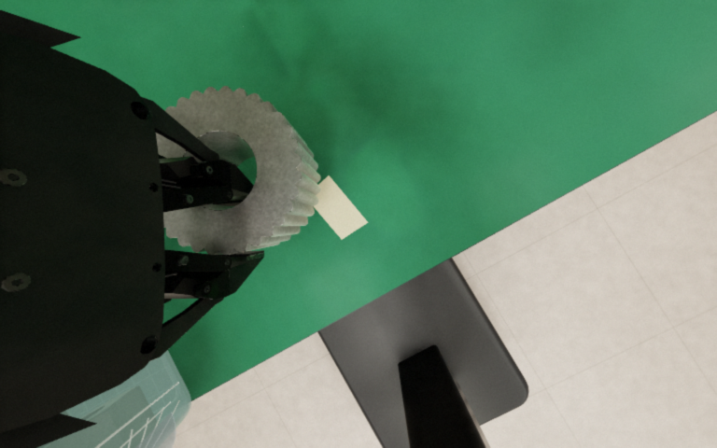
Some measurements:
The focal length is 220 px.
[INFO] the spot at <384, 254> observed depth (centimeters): 21.7
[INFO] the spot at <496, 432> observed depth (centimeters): 101.2
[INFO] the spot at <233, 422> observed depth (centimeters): 112.9
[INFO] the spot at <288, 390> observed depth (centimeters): 110.1
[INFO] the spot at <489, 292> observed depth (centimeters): 101.3
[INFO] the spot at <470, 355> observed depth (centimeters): 76.6
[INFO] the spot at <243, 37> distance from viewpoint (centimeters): 23.0
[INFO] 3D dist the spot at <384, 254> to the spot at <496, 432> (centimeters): 137.6
